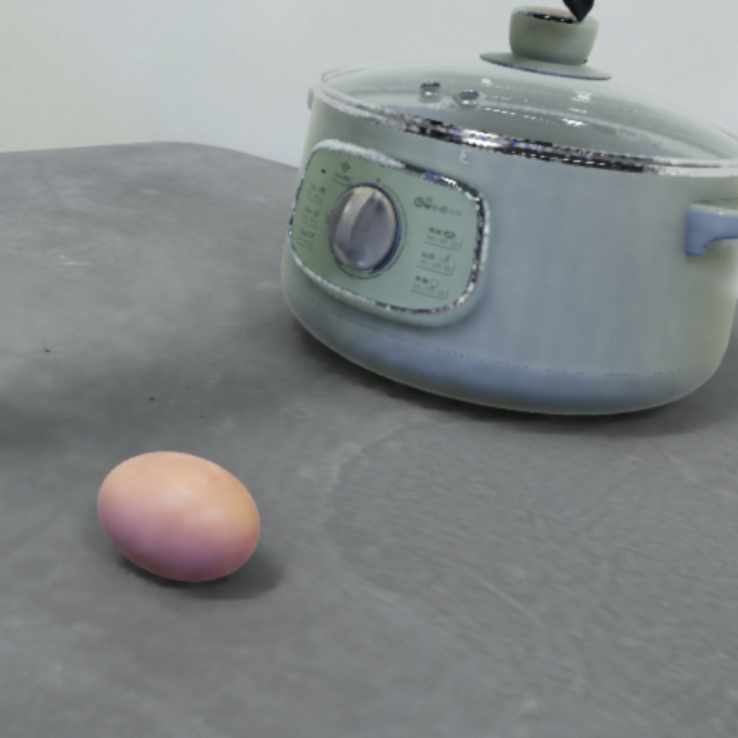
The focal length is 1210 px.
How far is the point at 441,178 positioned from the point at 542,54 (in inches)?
4.72

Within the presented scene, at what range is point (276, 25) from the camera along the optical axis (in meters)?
1.104

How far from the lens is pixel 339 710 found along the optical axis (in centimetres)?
36.5

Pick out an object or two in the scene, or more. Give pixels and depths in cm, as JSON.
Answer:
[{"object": "clear glass lid", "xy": [495, 97], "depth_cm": 57.6}, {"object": "brown egg", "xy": [183, 530], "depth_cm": 39.7}, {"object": "pale green electric pot", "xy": [628, 250], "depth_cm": 55.9}]

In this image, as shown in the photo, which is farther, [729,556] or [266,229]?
[266,229]

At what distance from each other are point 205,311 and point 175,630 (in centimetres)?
32.7

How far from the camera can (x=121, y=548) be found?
41.1 centimetres

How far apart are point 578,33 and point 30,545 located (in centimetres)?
37.8

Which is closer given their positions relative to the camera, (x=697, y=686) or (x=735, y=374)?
(x=697, y=686)

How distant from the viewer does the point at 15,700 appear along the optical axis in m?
0.347

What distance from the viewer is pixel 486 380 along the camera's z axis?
1.885 ft

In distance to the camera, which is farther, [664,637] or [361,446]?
[361,446]

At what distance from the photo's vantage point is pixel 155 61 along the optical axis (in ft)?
3.899

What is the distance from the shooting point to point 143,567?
1.356 feet

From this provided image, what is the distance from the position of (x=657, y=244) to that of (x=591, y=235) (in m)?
0.034

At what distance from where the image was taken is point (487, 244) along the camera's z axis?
552 mm

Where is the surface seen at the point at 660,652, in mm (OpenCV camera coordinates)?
(101, 98, 423)

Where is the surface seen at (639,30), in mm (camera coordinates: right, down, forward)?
(207, -259, 930)
